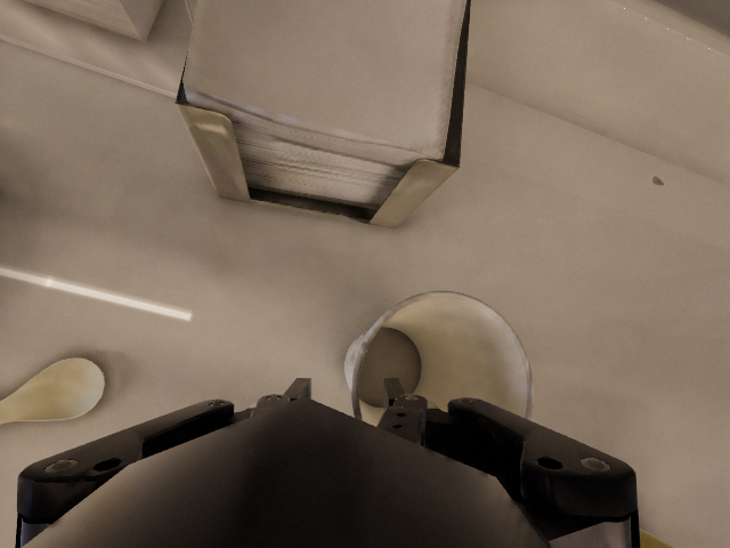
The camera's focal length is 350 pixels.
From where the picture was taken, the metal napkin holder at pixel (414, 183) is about 8.1 inches away.
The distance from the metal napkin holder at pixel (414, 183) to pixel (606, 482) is 6.5 inches.
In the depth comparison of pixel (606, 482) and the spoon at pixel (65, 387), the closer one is pixel (606, 482).
